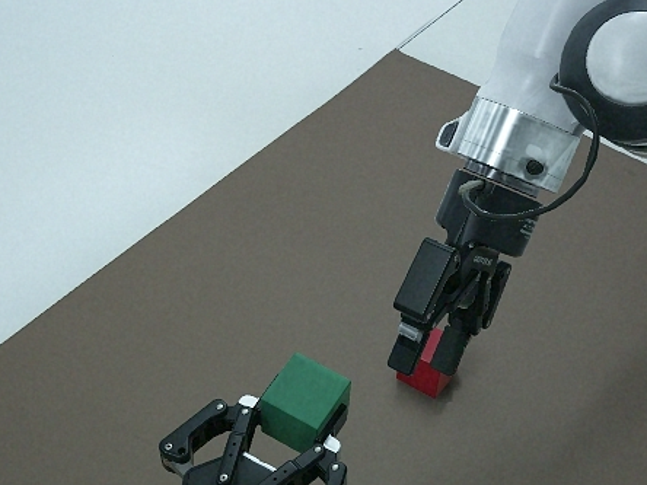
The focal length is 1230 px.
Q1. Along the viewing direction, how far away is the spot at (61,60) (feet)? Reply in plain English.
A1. In camera coordinates, the spot at (61,60) has a depth of 5.6 ft.

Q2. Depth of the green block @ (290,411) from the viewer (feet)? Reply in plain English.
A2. The distance between the camera and the green block @ (290,411) comes out to 2.9 ft.

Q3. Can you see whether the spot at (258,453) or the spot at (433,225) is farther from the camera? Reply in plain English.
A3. Of the spot at (258,453) and the spot at (433,225), the more distant from the viewpoint is the spot at (433,225).

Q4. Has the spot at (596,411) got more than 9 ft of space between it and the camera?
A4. No

